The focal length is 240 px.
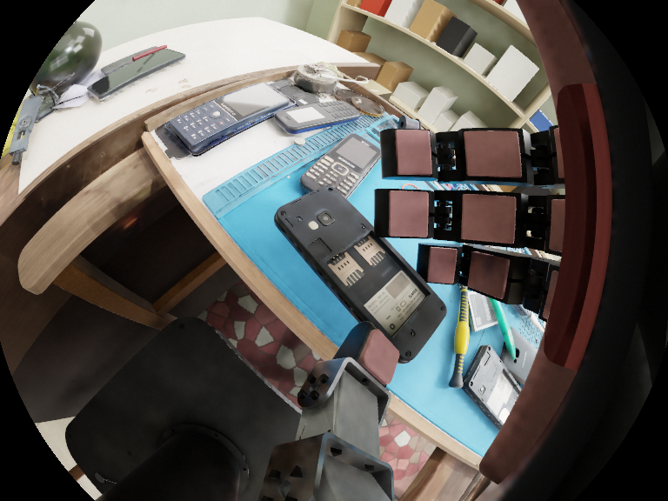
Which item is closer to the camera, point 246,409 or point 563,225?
point 563,225

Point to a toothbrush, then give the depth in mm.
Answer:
[505, 325], 198 mm

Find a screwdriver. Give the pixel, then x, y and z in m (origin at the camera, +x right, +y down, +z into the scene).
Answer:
(464, 342), at (0.113, 0.080, 0.175)

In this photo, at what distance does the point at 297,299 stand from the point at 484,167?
0.469ft

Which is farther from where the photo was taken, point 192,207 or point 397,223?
point 192,207

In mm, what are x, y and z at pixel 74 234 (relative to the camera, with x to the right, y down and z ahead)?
(-266, -16, 139)

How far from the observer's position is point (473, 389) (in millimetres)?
160

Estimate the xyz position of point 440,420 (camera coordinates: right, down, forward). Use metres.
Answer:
(0.091, 0.145, 0.153)

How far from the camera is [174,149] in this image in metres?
0.189

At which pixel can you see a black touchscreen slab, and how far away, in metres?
[128,75], 0.196 metres

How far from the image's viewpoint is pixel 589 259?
0.039 metres

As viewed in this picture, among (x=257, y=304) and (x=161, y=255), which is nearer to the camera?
(x=161, y=255)

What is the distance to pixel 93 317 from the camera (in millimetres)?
284

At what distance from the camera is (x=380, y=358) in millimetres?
99

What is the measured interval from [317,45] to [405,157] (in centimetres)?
57.1

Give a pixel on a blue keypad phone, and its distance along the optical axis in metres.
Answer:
(220, 115), 0.203 metres

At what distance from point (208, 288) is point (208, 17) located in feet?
4.754

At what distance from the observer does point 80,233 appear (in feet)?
0.467

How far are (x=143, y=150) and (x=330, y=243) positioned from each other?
0.259m

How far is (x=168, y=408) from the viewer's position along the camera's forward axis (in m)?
0.329

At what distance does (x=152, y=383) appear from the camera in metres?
0.340
